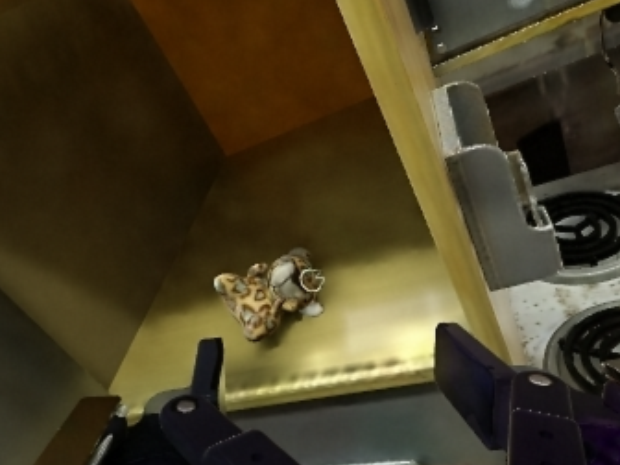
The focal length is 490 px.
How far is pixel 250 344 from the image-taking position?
1.047 feet

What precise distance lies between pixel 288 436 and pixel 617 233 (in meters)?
0.375

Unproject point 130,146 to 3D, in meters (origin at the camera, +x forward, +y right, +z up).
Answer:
(0.448, -0.174, 0.081)

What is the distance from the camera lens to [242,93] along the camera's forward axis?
57.3 cm

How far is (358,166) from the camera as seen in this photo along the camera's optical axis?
44.4cm

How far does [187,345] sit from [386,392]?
150 mm

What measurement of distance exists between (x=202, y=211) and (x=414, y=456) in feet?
1.065

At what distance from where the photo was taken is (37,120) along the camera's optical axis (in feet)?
1.159

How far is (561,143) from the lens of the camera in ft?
1.900

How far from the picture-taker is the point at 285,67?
1.804ft

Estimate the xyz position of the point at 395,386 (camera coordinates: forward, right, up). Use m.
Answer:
(0.262, 0.043, -0.081)

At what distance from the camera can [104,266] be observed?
1.234 ft

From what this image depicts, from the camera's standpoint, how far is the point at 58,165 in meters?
0.360

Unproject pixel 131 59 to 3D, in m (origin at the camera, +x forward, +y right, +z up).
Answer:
(0.490, -0.188, 0.179)

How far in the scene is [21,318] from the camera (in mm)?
274
